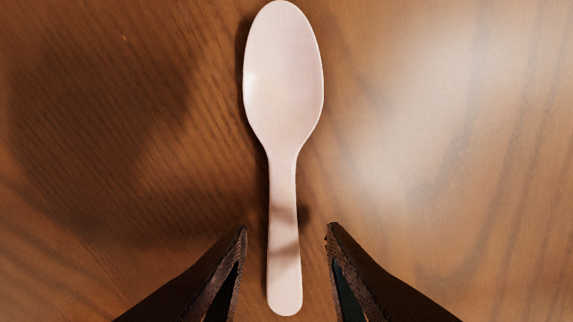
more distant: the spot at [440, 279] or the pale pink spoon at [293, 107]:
The spot at [440, 279].
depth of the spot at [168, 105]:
9.0 cm.
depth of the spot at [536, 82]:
8.9 cm.
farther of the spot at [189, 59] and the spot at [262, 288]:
The spot at [262, 288].
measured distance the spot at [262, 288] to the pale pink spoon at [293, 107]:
11.5 cm.
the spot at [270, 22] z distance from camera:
7.0 cm.
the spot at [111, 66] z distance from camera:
8.4 cm.
